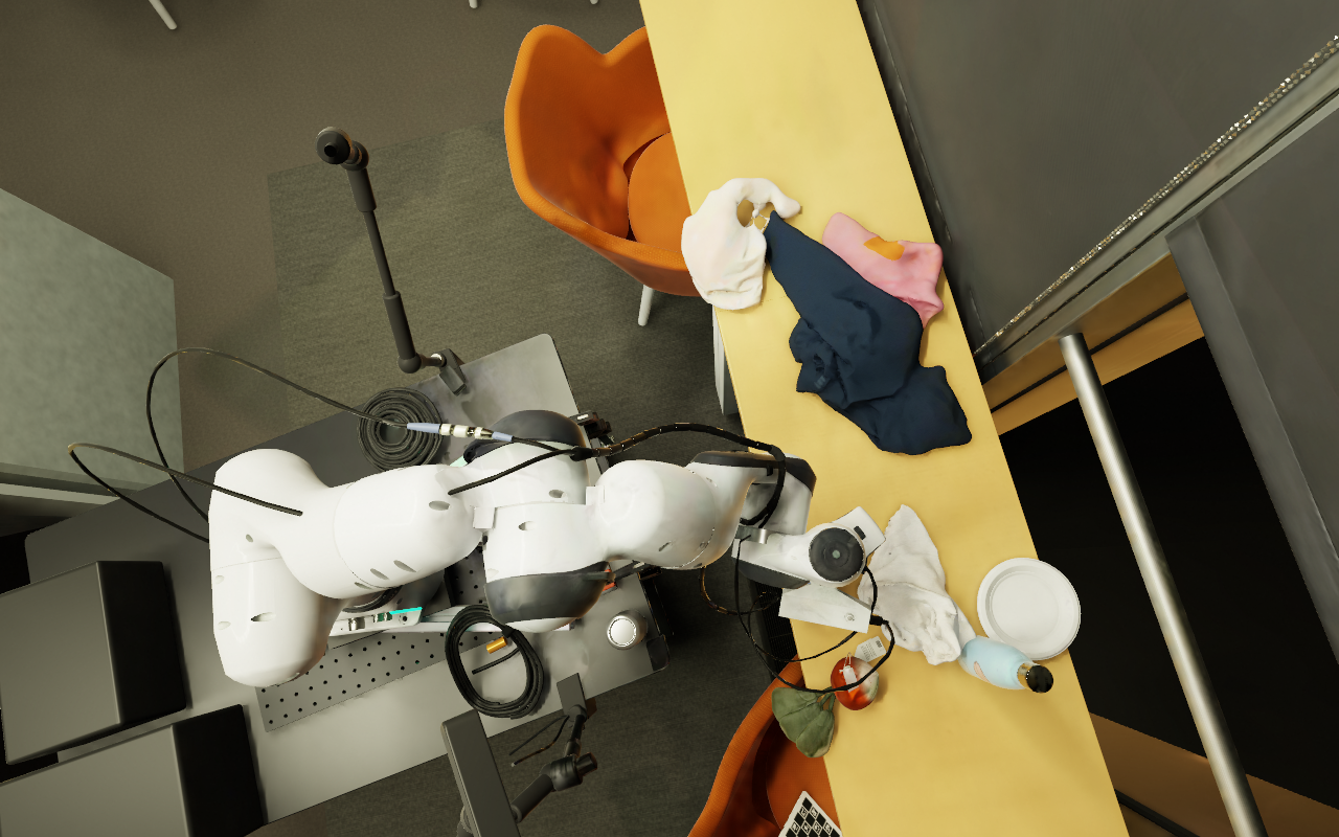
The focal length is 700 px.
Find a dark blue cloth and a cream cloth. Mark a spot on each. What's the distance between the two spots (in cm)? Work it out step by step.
Dark blue cloth: at (843, 355), depth ~ 129.2 cm
Cream cloth: at (730, 270), depth ~ 135.3 cm
Difference across the image ~ 26.6 cm
Depth difference = 135.3 - 129.2 = 6.1 cm
Total distance = sqrt(difference across the image**2 + depth difference**2) = sqrt(26.6**2 + 6.1**2) = 27.3 cm
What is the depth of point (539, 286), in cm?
224.7
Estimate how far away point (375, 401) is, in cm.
120.9
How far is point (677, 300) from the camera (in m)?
2.20
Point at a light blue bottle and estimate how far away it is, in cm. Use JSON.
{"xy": [999, 664], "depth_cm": 104.5}
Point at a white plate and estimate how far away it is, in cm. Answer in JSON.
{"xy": [1038, 627], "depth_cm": 122.5}
